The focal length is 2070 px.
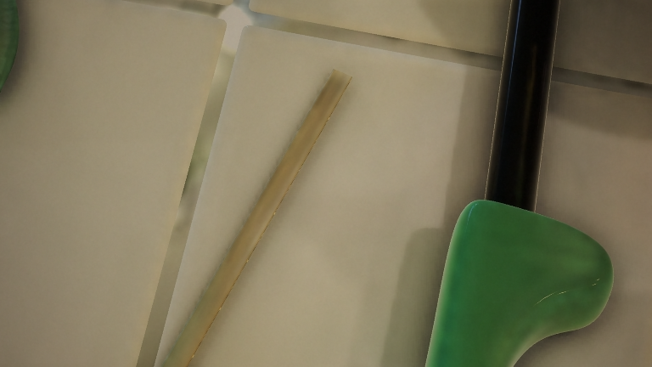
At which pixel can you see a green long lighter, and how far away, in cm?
(544, 289), 44.5 cm

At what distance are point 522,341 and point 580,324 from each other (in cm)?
1.9

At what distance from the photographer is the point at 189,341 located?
18.09 inches

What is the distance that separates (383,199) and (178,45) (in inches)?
2.53

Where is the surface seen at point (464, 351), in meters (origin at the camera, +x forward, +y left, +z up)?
(0.437, -0.029, -0.035)

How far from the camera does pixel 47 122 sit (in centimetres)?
48.9

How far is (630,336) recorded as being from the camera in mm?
465

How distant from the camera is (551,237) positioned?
452 millimetres

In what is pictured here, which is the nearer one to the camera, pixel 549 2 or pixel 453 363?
pixel 453 363

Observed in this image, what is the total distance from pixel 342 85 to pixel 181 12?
0.148 feet

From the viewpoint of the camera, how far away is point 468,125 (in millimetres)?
491

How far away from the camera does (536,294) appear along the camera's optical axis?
0.445m

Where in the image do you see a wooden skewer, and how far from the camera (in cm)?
[248, 241], 47.2 cm

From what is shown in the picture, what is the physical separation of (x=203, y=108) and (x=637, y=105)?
10.3 cm

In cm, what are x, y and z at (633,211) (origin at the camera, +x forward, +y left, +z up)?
(48.0, -7.1, -0.7)

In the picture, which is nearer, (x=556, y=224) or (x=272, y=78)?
(x=556, y=224)

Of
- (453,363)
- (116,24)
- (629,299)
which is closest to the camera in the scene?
(453,363)

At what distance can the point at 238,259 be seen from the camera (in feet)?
1.541

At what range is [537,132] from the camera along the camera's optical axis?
471mm
